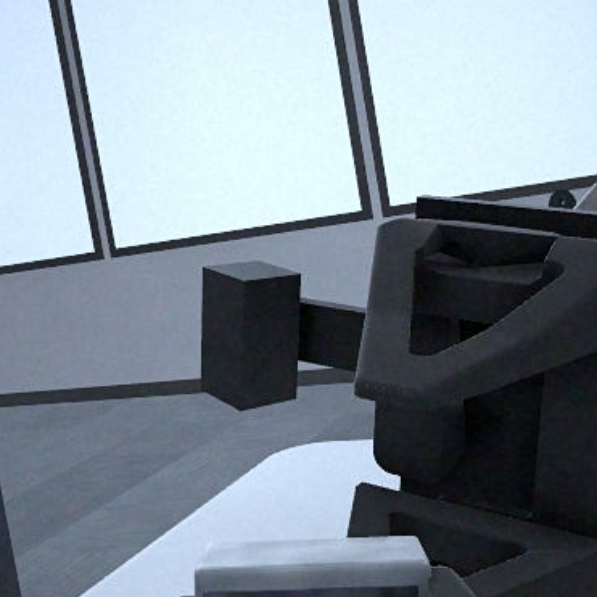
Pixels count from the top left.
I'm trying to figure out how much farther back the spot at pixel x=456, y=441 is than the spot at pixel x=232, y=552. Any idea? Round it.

0.16 meters.

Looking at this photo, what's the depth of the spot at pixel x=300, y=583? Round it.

0.10 meters.

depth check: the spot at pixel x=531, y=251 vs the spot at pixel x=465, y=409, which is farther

The spot at pixel x=465, y=409.

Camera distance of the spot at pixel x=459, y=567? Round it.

0.26 meters.

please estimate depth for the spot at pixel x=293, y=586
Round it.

0.10 meters.

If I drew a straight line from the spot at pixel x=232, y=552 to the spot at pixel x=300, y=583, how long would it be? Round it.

0.01 meters.

